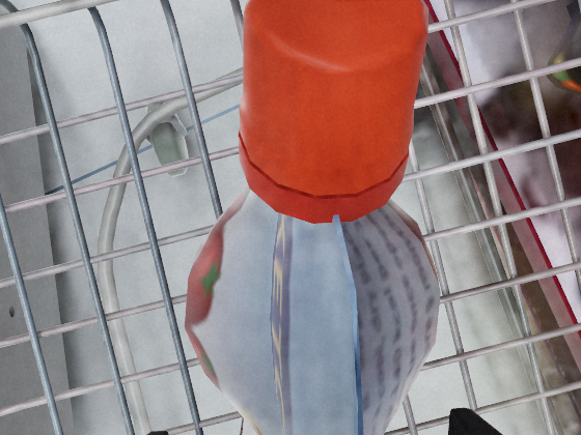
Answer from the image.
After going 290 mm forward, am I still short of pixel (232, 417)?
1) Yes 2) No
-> 2
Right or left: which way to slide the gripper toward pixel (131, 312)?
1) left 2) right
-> 1
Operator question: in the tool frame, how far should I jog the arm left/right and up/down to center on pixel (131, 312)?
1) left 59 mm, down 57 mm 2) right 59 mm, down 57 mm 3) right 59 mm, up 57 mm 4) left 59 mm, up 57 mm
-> 1
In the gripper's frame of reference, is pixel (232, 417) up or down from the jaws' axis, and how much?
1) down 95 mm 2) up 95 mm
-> 1
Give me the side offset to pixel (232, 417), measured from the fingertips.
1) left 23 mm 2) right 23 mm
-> 1
